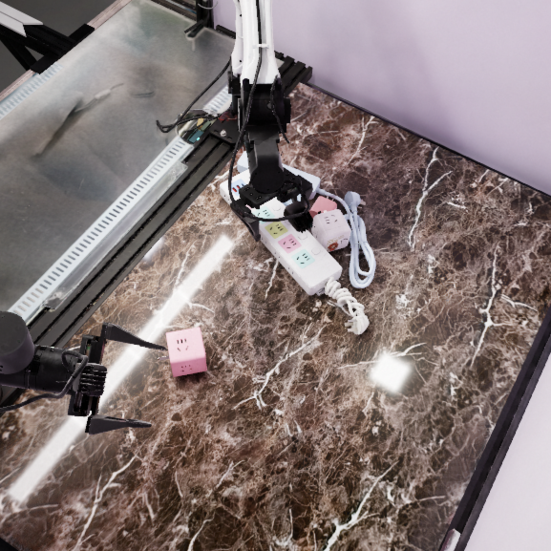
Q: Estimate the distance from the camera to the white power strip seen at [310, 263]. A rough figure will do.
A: I'd estimate 4 feet.
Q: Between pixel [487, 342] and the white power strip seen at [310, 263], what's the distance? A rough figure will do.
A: It comes to 1 foot.
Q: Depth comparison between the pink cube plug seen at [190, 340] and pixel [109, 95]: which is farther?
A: It would be pixel [109, 95].
